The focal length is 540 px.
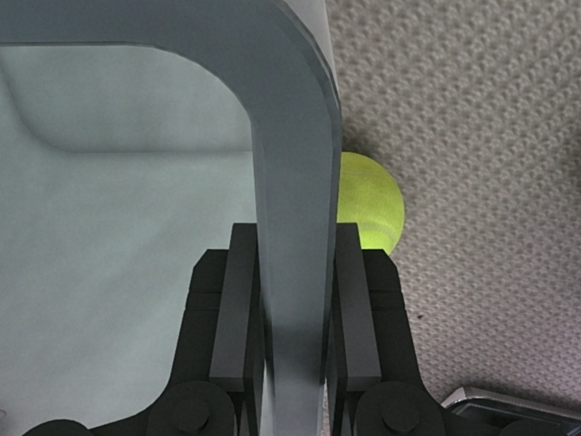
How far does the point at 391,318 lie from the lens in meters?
0.10

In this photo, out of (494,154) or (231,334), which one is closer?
(231,334)

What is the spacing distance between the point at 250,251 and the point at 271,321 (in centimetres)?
1.6

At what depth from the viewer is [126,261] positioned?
203 millimetres

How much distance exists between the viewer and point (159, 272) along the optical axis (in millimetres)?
199

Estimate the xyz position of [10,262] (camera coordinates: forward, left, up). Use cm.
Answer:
(20.2, 10.4, -1.7)

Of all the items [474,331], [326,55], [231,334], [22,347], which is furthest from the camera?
[474,331]

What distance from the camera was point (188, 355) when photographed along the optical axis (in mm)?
89

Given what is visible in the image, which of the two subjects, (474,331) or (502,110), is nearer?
(502,110)

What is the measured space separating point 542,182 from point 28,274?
0.925 ft

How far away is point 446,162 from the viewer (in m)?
0.32

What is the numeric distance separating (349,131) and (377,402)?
237 millimetres

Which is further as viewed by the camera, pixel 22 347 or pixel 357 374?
pixel 22 347

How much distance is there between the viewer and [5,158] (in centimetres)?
22.7

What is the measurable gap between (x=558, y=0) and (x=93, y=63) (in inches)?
8.42

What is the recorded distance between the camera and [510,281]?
1.260 feet

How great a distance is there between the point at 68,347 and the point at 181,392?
0.368 ft

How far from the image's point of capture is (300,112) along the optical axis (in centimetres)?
6.4

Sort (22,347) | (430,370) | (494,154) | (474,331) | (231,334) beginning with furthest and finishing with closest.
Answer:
1. (430,370)
2. (474,331)
3. (494,154)
4. (22,347)
5. (231,334)

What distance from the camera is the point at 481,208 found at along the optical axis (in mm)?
340

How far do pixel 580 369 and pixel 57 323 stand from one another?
0.43 metres

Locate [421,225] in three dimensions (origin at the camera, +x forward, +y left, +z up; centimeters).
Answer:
(34.8, -8.4, -0.5)

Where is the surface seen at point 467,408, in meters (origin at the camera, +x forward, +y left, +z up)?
(0.491, -0.160, -0.173)
